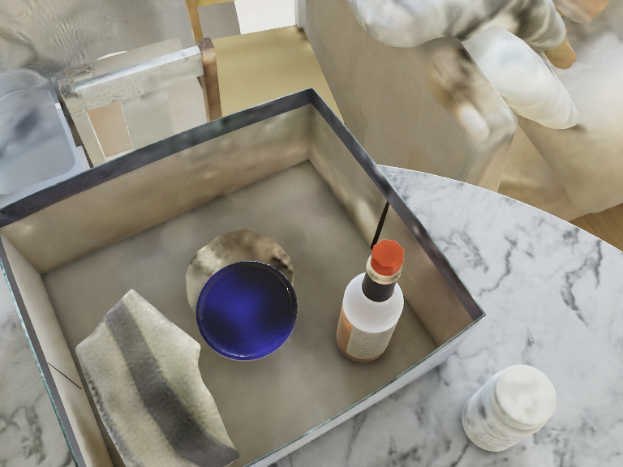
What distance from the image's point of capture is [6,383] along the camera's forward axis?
539mm

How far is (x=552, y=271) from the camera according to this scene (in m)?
0.612

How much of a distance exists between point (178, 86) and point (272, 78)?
20.8cm

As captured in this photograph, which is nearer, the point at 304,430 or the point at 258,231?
the point at 304,430

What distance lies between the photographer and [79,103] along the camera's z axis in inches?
40.52

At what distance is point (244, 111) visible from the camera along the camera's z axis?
1.806 ft

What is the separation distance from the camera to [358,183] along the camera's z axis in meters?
0.575

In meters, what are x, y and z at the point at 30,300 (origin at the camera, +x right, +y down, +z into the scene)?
(-0.234, 0.056, 0.501)

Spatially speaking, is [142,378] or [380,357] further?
[380,357]

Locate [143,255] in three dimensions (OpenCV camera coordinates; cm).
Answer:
(-16.8, 2.2, 60.2)

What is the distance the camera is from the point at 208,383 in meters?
0.542

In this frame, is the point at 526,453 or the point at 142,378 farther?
the point at 526,453

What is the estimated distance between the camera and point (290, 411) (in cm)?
53.2

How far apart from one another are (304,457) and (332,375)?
0.075 meters

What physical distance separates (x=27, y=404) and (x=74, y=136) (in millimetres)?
1013

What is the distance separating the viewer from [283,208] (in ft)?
2.083

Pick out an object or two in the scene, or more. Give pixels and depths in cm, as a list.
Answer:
- red capped bottle (380,299): 45.5 cm
- blue lid (230,316): 50.7 cm
- white pill bottle (484,415): 47.6 cm
- striped cloth (131,349): 46.0 cm

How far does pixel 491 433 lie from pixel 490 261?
191mm
